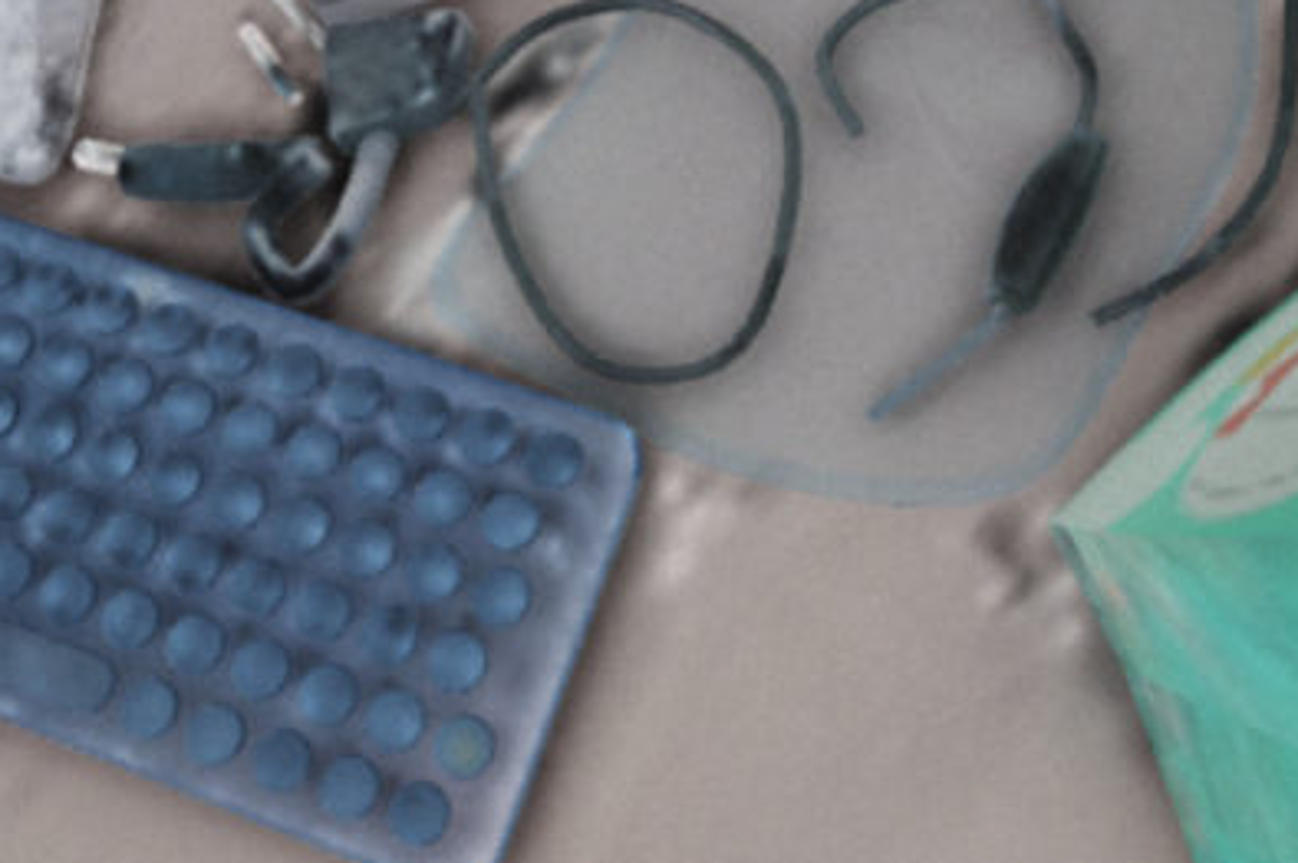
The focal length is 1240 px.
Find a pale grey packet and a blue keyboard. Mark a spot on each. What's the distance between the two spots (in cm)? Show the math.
Pale grey packet: pixel (11, 11), depth ≈ 35.3 cm
Blue keyboard: pixel (420, 614), depth ≈ 29.8 cm
Offset in the image plane ≈ 20.6 cm
Depth offset = 35.3 - 29.8 = 5.5 cm
Straight-line distance = √(offset in the image plane² + depth offset²) = √(20.6² + 5.5²) = 21.3 cm
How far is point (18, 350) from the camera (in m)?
0.320
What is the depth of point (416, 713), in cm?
29.2
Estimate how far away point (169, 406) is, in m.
0.314
